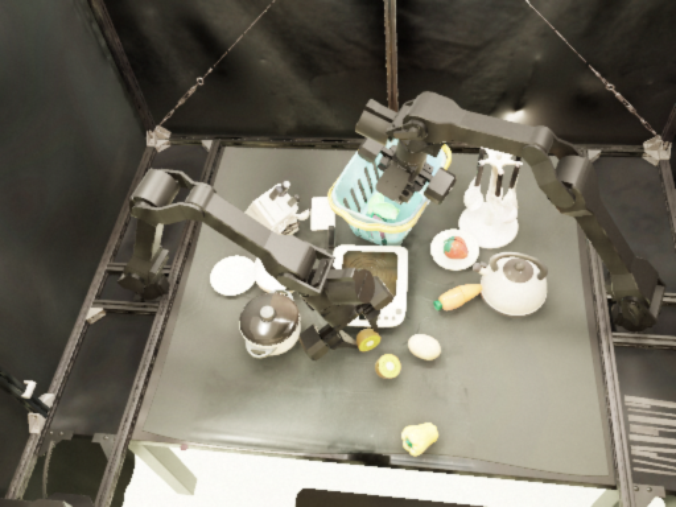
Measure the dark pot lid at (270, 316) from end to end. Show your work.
True span ~ 11.3 cm
Edges: (248, 339), (290, 297)
Span in the image = sqrt((290 - 248)**2 + (339 - 297)**2) = 59 px
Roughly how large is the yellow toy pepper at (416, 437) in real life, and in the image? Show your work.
True span ~ 5.8 cm
Edges: (408, 446), (431, 422)
Span in the image = sqrt((431 - 408)**2 + (446 - 422)**2) = 33 px
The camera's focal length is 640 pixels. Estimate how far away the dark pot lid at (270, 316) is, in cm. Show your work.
Distance = focal length * true span / span in the image = 640 * 11.3 / 59 = 122.6 cm
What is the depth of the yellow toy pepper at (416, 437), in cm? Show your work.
Distance = focal length * true span / span in the image = 640 * 5.8 / 33 = 112.5 cm
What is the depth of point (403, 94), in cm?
140.6
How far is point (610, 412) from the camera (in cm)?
110.0
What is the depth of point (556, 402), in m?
1.136
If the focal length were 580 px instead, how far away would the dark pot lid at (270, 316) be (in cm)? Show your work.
Distance = focal length * true span / span in the image = 580 * 11.3 / 59 = 111.1 cm
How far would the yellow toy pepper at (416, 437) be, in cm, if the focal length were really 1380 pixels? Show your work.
Distance = focal length * true span / span in the image = 1380 * 5.8 / 33 = 242.5 cm
